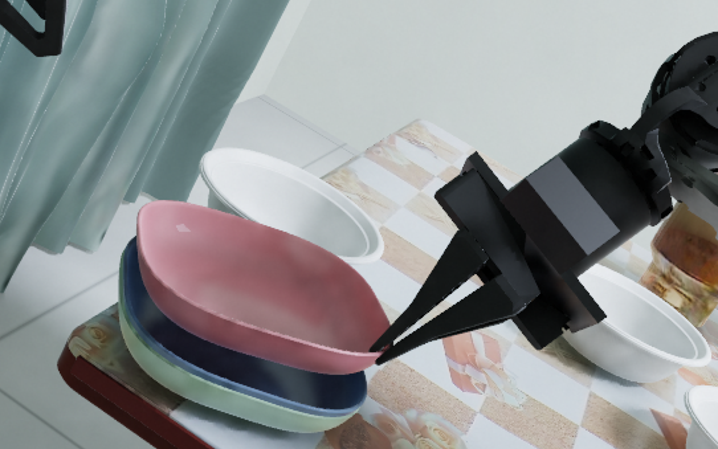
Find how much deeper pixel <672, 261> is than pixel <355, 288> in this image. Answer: 0.411 meters.
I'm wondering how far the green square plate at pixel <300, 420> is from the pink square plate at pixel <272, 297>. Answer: 0.093 meters.
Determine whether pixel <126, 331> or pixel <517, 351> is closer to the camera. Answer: Pixel <126, 331>.
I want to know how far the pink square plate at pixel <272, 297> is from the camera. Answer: 0.672 meters.
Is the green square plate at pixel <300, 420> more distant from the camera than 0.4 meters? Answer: Yes.
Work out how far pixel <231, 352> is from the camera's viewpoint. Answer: 0.655 meters.
